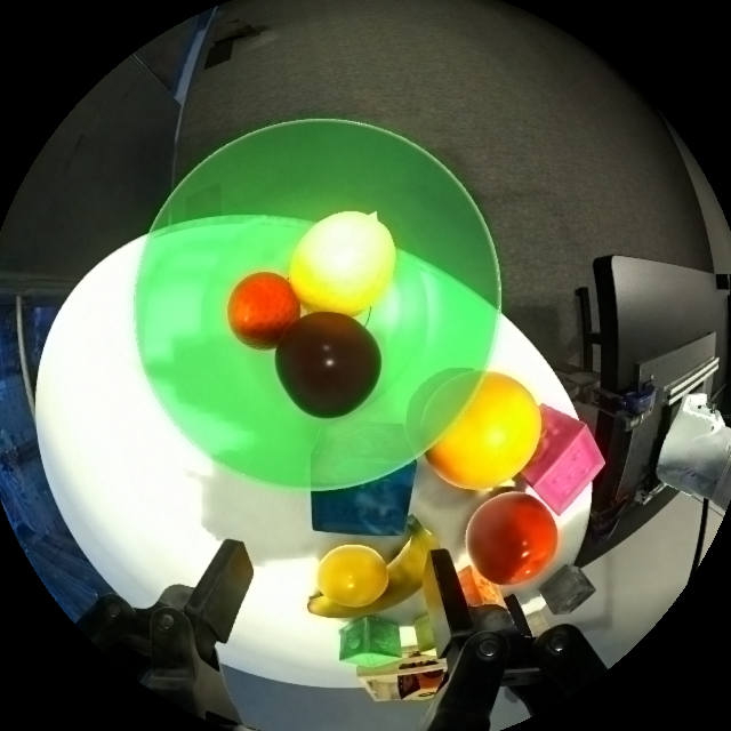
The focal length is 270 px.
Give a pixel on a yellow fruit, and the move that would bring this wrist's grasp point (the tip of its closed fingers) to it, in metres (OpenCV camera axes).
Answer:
[347, 570], offset (-0.001, 0.077, 0.070)

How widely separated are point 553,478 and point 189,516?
12.35 inches

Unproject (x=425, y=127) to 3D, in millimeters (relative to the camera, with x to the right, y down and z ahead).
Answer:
(330, -1312, 1040)

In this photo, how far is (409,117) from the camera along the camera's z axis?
40.44 inches

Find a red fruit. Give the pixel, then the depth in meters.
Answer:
(509,530), 0.141 meters

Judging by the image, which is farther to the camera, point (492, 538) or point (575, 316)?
point (575, 316)

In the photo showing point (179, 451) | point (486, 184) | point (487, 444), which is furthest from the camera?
point (486, 184)

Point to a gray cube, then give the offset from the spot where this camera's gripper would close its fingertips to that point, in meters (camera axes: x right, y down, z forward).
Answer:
[556, 589], offset (0.264, 0.224, 0.113)

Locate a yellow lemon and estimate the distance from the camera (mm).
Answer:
(361, 260), 112 mm

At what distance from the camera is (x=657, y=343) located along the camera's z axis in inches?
9.50

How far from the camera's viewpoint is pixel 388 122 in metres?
1.036

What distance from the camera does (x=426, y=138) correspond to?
105.5 cm

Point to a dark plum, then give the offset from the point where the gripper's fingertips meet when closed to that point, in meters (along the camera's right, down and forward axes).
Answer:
(344, 359), offset (0.003, -0.074, 0.026)

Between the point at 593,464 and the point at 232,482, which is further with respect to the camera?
the point at 232,482

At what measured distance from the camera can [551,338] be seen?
1237 mm

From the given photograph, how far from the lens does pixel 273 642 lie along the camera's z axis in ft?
0.796

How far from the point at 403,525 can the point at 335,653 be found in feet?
1.285

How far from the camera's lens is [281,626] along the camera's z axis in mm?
230

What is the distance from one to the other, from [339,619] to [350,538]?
0.166 meters

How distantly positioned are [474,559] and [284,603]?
0.232 meters

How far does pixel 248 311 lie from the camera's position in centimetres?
11.3

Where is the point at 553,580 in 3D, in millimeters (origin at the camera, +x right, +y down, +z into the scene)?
(255, 292, 215)

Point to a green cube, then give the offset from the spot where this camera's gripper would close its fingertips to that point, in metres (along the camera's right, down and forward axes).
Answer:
[364,635], offset (0.011, 0.238, 0.110)
